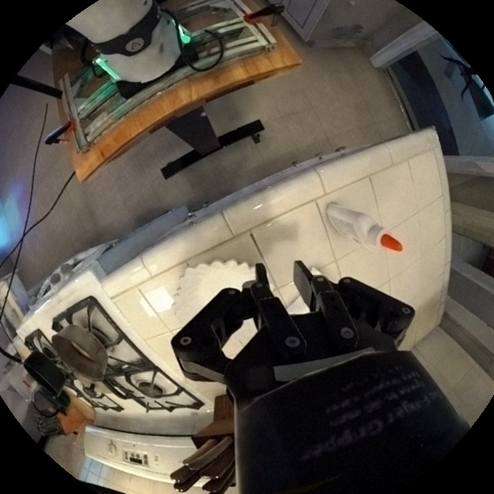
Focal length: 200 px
**Question:** Estimate the vertical offset, in the gripper's frame, from the end-effector axis to the white glue bottle at column 342, row 218. I need it in cm. No need to be exact. Answer in a sentence.
**Answer:** For the arm to point straight at the white glue bottle at column 342, row 218, its up/down shift in the gripper's own frame is 4cm up.

**Question:** What's the left/right, up/down, in/out move that gets the jaws onto the surface at column 374, row 162, in cm? No need to be exact. Answer in a sentence.
**Answer:** The gripper-frame move from the fingertips to the surface at column 374, row 162 is 19cm to the right, 13cm up and 13cm forward.

**Question:** In the image from the wrist camera, what shift lines the gripper up on the surface at column 160, row 61, in cm? No need to be exact. Answer in a sentence.
**Answer:** Depth aside, aligning with the surface at column 160, row 61 needs a move of 17cm to the left and 32cm up.

**Question:** What side-to-side motion aligns the claw with the white glue bottle at column 342, row 218, in cm? No need to be exact. Answer in a sentence.
**Answer:** To line the gripper up with the white glue bottle at column 342, row 218, it needs to move 10cm to the right.

**Question:** Give the sideways, vertical and forward/back distances from the fingertips to the surface at column 377, row 160. I need it in cm. No need to be exact. Answer in a sentence.
**Answer:** Getting the fingertips onto the surface at column 377, row 160 requires moving 20cm to the right, 13cm up and 13cm forward.

**Question:** Determine if the end effector, advanced 6cm along its pointing direction, would still be short of the white glue bottle at column 342, row 218. Yes or no?
**Answer:** yes

**Question:** If I'm looking through this camera, how far away is the surface at column 160, row 61, in cm? No need to be exact. Answer in a sentence.
**Answer:** Seen from the camera, the surface at column 160, row 61 lies at a depth of 22cm.

